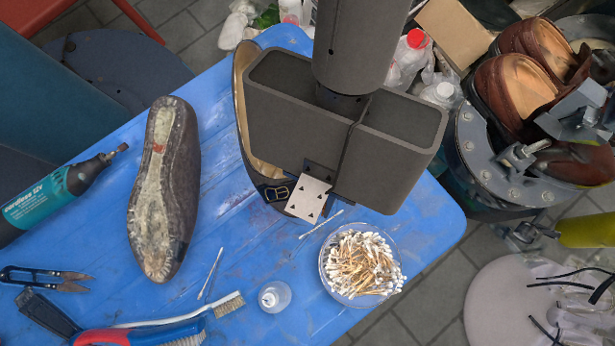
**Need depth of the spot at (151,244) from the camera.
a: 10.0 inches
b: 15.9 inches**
b

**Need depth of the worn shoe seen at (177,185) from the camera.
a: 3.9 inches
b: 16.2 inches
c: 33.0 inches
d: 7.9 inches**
b

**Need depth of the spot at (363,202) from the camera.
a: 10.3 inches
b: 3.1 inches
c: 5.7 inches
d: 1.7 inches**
a

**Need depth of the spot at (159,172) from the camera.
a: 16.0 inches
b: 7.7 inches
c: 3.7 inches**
a

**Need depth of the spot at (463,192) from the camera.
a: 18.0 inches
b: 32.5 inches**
b

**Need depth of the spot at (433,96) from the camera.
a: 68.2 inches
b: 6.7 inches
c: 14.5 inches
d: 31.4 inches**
d

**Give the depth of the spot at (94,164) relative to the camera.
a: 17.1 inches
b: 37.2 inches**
a

